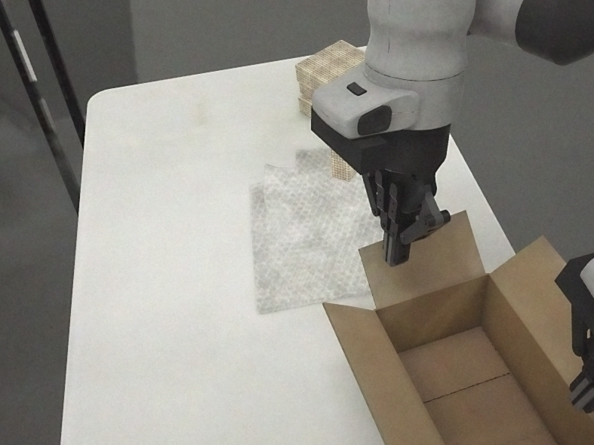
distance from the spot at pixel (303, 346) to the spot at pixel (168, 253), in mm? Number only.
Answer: 253
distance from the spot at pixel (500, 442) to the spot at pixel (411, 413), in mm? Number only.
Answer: 152
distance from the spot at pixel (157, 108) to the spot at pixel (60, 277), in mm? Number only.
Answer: 965
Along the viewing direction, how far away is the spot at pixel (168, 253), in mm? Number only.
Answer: 1014
